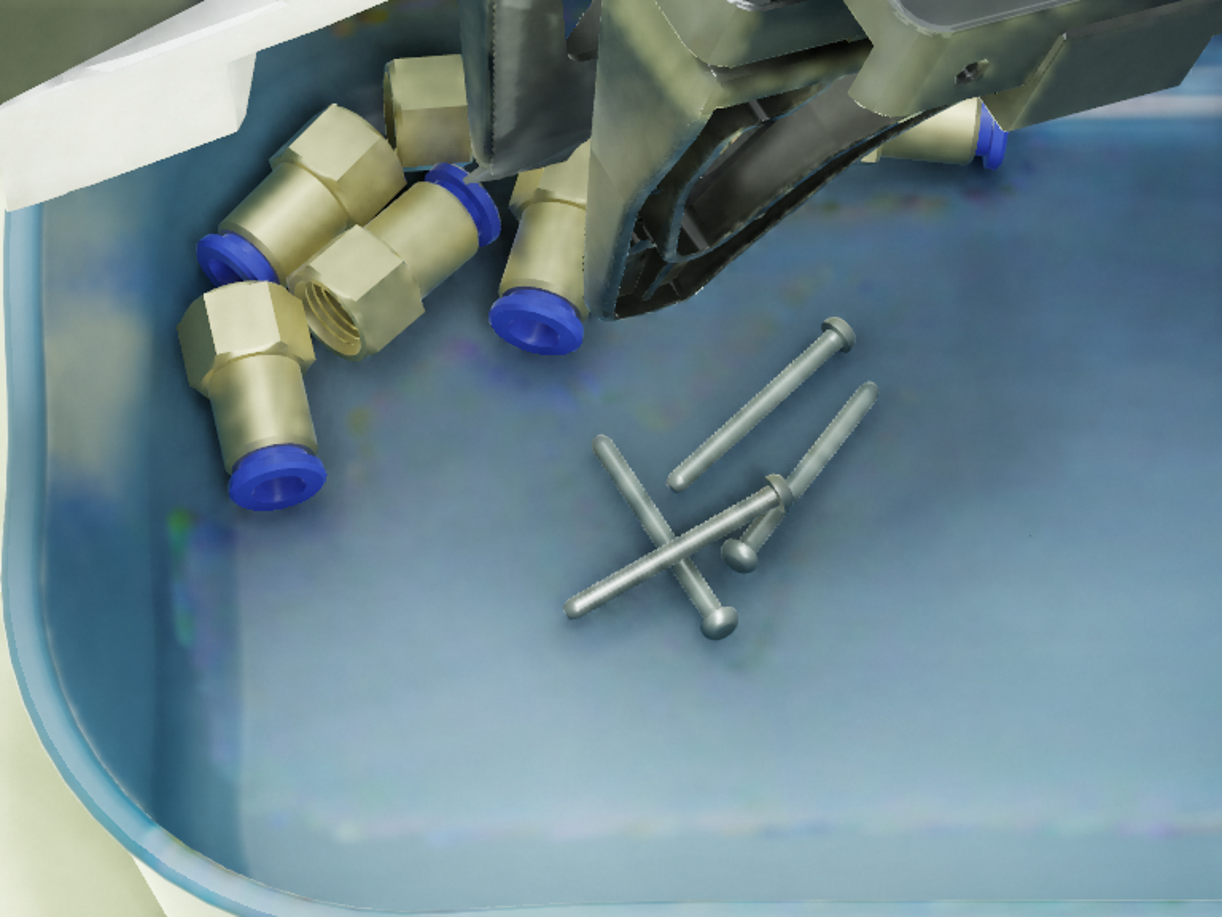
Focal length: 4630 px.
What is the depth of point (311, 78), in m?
0.622
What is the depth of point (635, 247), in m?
0.516
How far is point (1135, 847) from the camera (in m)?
0.574
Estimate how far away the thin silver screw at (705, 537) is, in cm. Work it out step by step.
True size ≈ 3.2 cm
Edges: (574, 619), (789, 485)
Size in pixels = √((789 - 574)² + (619 - 485)²) = 253 px
Distance from the camera = focal length × true size / size in pixels = 4630 × 3.2 / 253 = 58.6 cm
